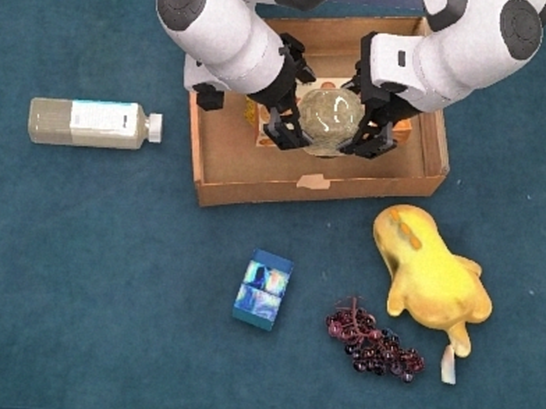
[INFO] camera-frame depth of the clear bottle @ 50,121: 5.6ft
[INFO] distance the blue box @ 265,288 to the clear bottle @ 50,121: 1.3ft
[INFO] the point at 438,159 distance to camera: 5.6ft
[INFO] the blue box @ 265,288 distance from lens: 5.4ft
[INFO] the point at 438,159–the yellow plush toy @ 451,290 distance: 0.6ft
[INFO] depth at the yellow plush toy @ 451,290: 5.3ft
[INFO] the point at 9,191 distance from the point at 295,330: 1.6ft
